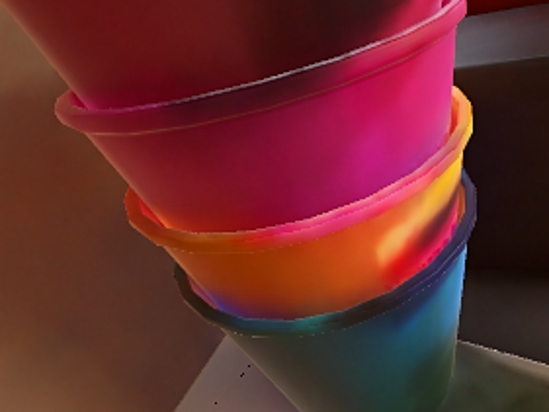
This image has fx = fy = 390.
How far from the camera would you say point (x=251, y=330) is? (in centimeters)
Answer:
Approximately 8.5 centimeters.
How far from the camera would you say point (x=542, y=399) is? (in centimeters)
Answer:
Approximately 11.3 centimeters.
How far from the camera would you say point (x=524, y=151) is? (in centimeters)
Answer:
Approximately 14.0 centimeters.
